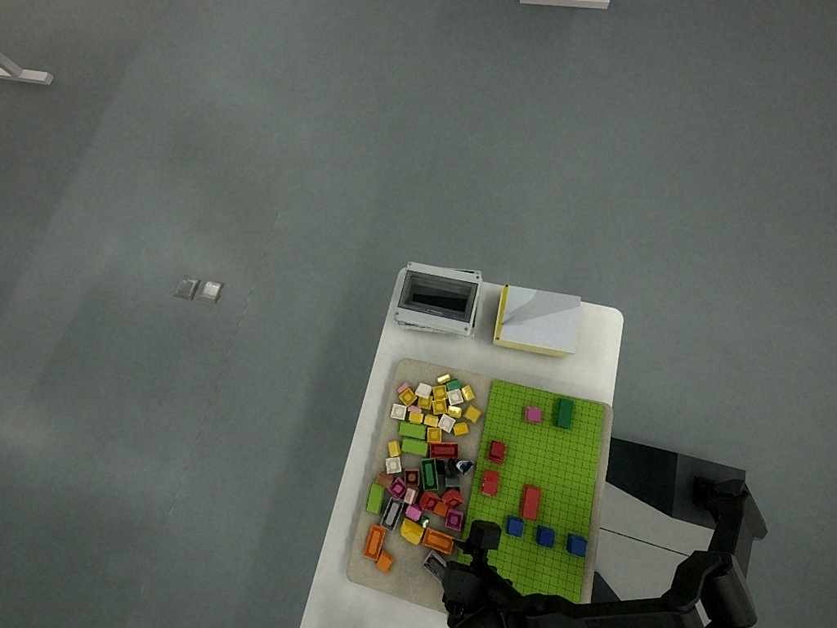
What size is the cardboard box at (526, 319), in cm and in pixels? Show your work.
True size ≈ 18.6 cm
Edges: (497, 315), (577, 327)
Size in the image = √((577 - 497)² + (327 - 315)²) = 81 px
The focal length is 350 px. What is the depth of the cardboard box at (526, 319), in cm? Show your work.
Distance from the camera = focal length × true size / size in the image = 350 × 18.6 / 81 = 80.4 cm
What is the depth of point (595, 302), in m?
1.657
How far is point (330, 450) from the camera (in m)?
1.634
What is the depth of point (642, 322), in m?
1.611
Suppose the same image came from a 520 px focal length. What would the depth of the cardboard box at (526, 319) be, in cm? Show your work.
Distance from the camera = focal length × true size / size in the image = 520 × 18.6 / 81 = 119.4 cm
